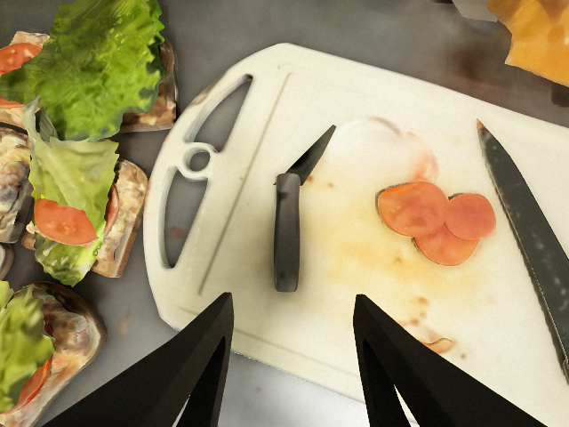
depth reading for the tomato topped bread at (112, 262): 24.3 centimeters.
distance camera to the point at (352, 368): 22.4 centimeters.
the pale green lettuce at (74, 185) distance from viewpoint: 22.8 centimeters.
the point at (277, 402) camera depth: 23.0 centimeters.
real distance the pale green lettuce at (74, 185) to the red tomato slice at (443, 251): 29.4 centimeters.
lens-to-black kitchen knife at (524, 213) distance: 24.0 centimeters.
